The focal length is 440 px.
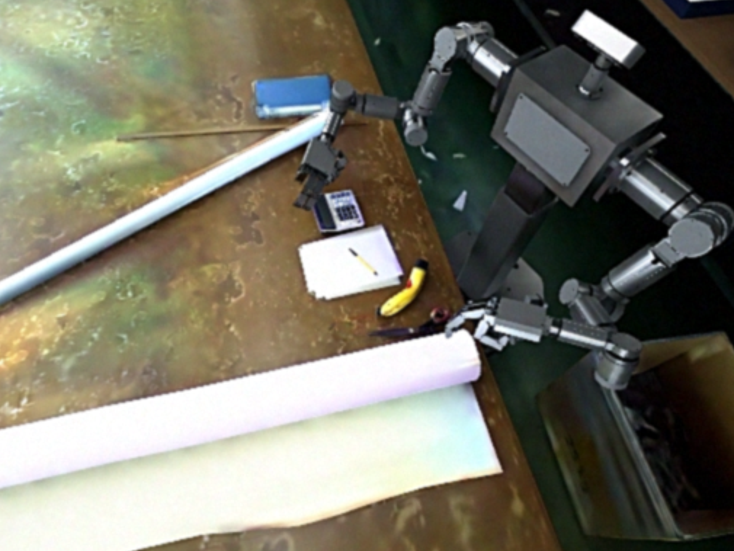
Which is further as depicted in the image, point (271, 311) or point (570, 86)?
point (271, 311)

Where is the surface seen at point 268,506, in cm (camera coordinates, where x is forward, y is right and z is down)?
(110.5, -24.8, 57.8)

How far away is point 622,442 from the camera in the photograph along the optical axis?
1525 millimetres

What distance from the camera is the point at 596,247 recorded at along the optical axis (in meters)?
2.579

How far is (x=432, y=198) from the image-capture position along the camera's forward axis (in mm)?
2702

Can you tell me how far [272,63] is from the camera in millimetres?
1928

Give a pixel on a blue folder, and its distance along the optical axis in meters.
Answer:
(269, 93), 1.812 meters

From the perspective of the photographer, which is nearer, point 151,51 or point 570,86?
point 570,86

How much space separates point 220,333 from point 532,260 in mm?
1846

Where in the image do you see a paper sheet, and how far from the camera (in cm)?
[335, 271], 143.5 cm

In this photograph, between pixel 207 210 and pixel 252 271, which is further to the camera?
pixel 207 210

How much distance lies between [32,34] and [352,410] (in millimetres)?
2160

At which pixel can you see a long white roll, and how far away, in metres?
(285, 138), 1.626 metres

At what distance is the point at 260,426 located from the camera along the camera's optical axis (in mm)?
1116

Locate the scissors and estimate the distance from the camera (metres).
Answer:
[442,323], 1.351 metres

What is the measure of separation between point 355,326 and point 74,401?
79.9 centimetres

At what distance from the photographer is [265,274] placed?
1424mm

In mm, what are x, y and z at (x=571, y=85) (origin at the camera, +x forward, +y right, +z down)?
(1065, 495, -460)

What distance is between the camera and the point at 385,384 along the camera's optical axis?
114.0 centimetres

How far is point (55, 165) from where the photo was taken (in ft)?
5.254

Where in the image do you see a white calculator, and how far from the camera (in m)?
(336, 212), 1.530 m

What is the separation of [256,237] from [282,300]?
10.06 inches
